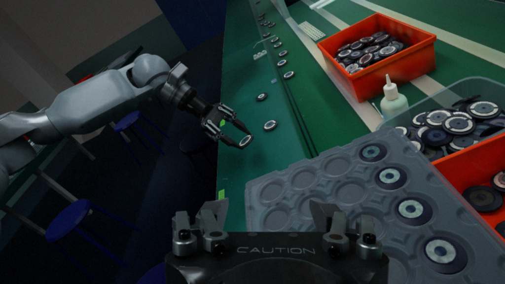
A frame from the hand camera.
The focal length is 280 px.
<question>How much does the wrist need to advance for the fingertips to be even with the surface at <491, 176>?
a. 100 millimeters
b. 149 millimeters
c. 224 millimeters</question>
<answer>c. 224 millimeters</answer>
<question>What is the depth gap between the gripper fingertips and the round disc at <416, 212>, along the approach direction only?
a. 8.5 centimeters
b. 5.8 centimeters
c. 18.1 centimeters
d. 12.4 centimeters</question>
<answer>d. 12.4 centimeters</answer>
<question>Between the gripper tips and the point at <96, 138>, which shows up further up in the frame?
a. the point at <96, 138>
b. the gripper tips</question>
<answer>a. the point at <96, 138></answer>
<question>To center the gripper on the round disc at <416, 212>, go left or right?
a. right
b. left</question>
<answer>a. right</answer>
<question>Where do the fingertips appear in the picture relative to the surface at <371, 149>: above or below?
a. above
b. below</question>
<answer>b. below</answer>
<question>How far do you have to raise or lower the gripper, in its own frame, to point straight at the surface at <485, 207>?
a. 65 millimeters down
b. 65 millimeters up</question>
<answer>a. 65 millimeters down</answer>
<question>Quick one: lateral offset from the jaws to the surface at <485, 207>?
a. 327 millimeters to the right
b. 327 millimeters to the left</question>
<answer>a. 327 millimeters to the right</answer>
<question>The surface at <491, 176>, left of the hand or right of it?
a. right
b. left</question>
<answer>a. right</answer>
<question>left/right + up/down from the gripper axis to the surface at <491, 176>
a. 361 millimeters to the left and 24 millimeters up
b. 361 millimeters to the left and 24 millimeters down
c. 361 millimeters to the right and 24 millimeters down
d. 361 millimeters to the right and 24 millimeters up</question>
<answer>c. 361 millimeters to the right and 24 millimeters down</answer>
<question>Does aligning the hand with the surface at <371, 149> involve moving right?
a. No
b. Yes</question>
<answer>b. Yes</answer>
